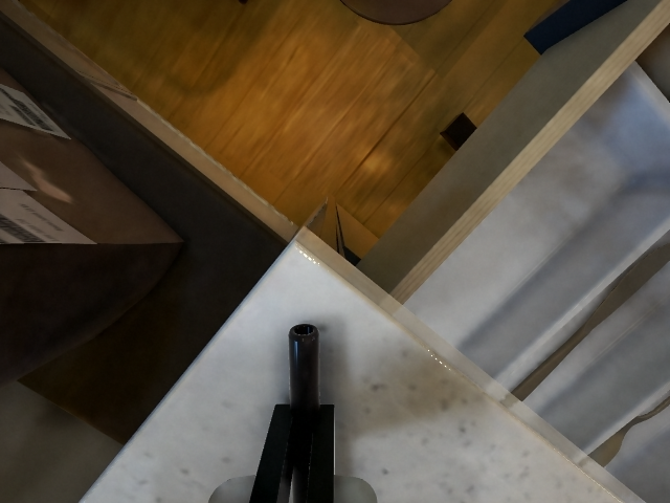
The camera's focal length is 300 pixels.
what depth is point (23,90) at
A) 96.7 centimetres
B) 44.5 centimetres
B
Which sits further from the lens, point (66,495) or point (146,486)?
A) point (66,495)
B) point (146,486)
A
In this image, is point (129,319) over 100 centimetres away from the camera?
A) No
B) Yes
A
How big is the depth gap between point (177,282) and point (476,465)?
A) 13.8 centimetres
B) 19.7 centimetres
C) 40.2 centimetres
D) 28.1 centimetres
C
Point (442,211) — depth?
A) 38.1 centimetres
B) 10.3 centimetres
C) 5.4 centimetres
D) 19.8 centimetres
D
